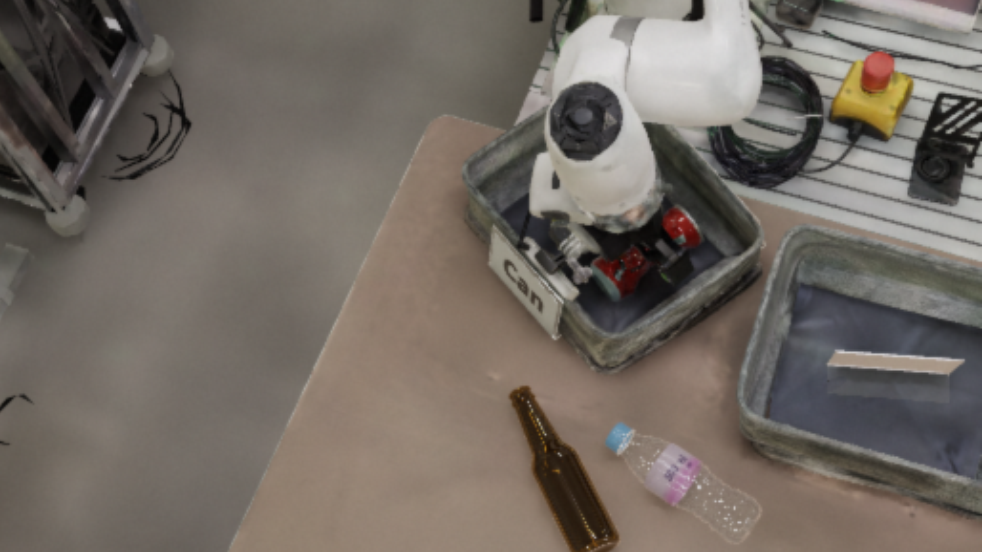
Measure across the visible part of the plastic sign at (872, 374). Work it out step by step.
Physical size ≈ 12.2 cm
Edges: (827, 371), (949, 380)
Apparent size = √((949 − 827)² + (380 − 371)²) = 122 px
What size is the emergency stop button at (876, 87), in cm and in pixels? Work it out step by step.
Physical size ≈ 11.6 cm
Edges: (850, 141), (892, 58)
Apparent size = √((892 − 850)² + (141 − 58)²) = 93 px
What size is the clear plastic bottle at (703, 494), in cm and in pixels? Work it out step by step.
Physical size ≈ 15.4 cm
Edges: (623, 441), (752, 527)
Apparent size = √((752 − 623)² + (527 − 441)²) = 155 px
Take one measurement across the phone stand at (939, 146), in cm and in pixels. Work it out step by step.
Physical size ≈ 6.8 cm
Edges: (917, 142), (975, 154)
Apparent size = √((975 − 917)² + (154 − 142)²) = 59 px
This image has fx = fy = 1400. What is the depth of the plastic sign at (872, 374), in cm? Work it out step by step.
Distance from the camera = focal length × physical size / apparent size = 1400 × 12.2 / 122 = 140.0 cm
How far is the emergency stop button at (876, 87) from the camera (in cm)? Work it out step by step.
Distance from the camera = focal length × physical size / apparent size = 1400 × 11.6 / 93 = 174.6 cm
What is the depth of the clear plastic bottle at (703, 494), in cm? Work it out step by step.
Distance from the camera = focal length × physical size / apparent size = 1400 × 15.4 / 155 = 139.1 cm
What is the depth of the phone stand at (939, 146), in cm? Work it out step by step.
Distance from the camera = focal length × physical size / apparent size = 1400 × 6.8 / 59 = 161.4 cm
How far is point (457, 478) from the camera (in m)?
1.509
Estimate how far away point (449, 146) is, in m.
1.690
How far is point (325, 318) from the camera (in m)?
2.581
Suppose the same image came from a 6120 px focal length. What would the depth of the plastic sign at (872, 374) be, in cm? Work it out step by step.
Distance from the camera = focal length × physical size / apparent size = 6120 × 12.2 / 122 = 612.0 cm
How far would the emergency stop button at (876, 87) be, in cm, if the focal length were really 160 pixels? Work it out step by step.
Distance from the camera = focal length × physical size / apparent size = 160 × 11.6 / 93 = 20.0 cm
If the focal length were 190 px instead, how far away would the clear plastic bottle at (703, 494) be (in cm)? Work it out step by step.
Distance from the camera = focal length × physical size / apparent size = 190 × 15.4 / 155 = 18.9 cm
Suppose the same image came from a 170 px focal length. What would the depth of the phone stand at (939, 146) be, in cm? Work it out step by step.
Distance from the camera = focal length × physical size / apparent size = 170 × 6.8 / 59 = 19.6 cm
